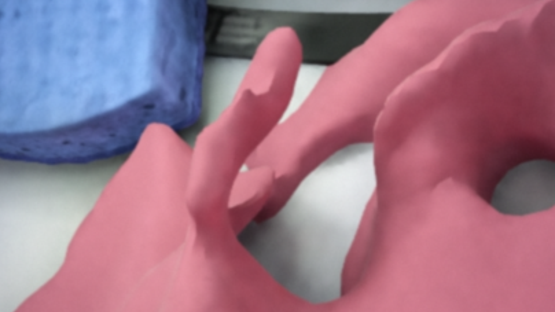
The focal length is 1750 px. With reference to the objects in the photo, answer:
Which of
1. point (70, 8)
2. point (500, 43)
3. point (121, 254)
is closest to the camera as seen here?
point (500, 43)

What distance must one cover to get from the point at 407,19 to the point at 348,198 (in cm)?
3.7

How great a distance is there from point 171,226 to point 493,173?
6.1 centimetres

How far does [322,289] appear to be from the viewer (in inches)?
13.08

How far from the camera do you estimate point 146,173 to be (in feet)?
1.120

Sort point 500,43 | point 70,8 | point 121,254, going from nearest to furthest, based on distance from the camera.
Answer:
point 500,43
point 121,254
point 70,8

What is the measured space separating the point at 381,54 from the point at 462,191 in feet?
0.129

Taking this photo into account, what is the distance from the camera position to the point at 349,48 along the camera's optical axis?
13.70 inches

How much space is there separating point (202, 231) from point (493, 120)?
0.183ft

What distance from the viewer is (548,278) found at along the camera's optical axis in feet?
0.957

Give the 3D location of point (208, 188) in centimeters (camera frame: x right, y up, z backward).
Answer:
(-1.1, -0.5, -28.6)

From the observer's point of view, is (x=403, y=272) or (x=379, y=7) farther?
(x=379, y=7)

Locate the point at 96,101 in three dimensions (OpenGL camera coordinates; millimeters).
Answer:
(-36, 11, -353)

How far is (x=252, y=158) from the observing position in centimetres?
35.1

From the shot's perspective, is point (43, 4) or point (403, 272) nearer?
point (403, 272)

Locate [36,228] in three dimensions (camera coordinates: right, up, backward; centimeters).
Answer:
(-5.2, -1.6, -37.6)

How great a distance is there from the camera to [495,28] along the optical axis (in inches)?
11.60

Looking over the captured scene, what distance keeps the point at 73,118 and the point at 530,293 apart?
10.9cm

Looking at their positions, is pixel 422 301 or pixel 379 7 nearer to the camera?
pixel 422 301

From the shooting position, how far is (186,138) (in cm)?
36.4

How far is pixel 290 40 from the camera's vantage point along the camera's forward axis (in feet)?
0.995

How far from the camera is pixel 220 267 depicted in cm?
29.2

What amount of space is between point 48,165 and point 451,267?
0.118m
